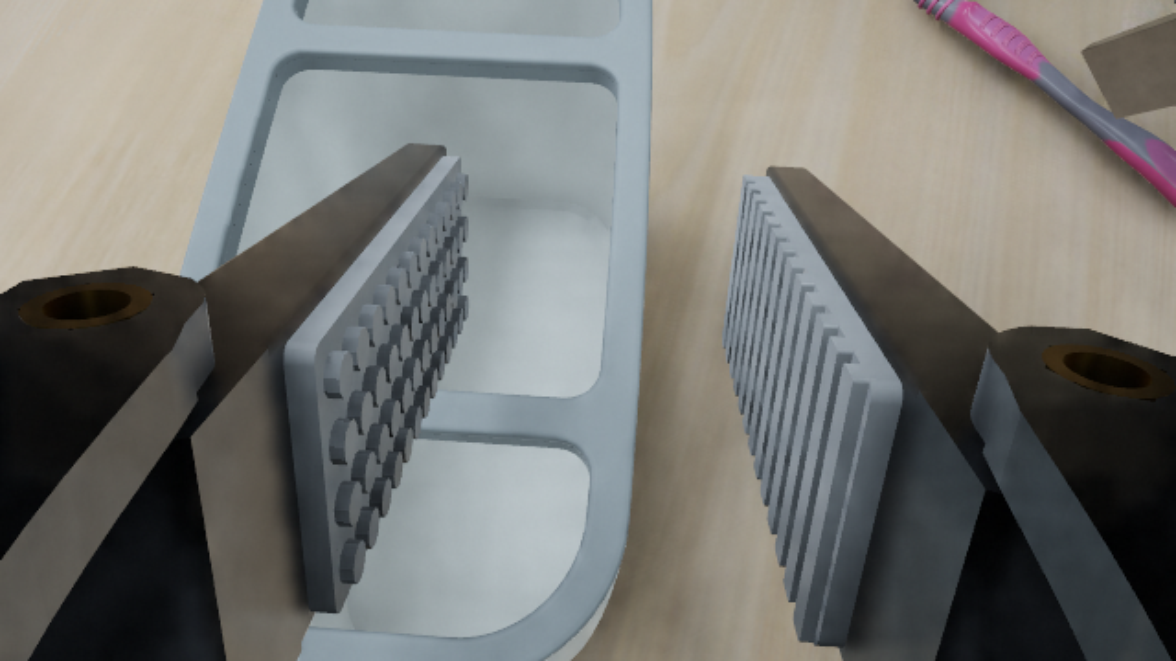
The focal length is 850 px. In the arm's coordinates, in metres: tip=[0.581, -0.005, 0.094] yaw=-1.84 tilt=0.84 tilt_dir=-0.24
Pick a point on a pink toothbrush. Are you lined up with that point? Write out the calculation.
Pink toothbrush: pixel (1107, 127)
Spot straight below the gripper: (598, 509)
Gap right in the image ≈ 0.160 m
Gap up in the image ≈ 0.134 m
Image right, in the arm's axes = (cos(yaw), sin(yaw)) = (cos(-1.84), sin(-1.84)) = (-0.266, -0.964)
Image up, in the arm's axes = (-sin(yaw), cos(yaw)) = (0.964, -0.266)
Move = gap right × image right + gap up × image up = 0.160 × (-0.266, -0.964) + 0.134 × (0.964, -0.266) = (0.087, -0.190) m
Goal = tip + move = (0.581, -0.005) + (0.087, -0.190) = (0.668, -0.195) m
Length of the move = √(0.087² + (-0.190)²) = 0.209 m
Lined up (within 0.02 m)? 0.209 ≥ 0.02, so no
